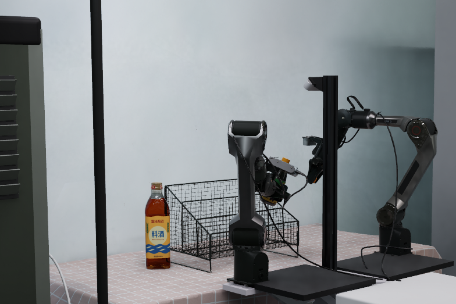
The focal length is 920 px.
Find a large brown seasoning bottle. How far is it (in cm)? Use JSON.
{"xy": [159, 205], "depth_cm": 271.7}
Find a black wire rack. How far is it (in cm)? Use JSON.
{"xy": [198, 248], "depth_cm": 272.0}
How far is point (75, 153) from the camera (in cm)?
284.8
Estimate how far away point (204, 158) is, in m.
3.18
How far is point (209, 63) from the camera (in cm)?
316.3
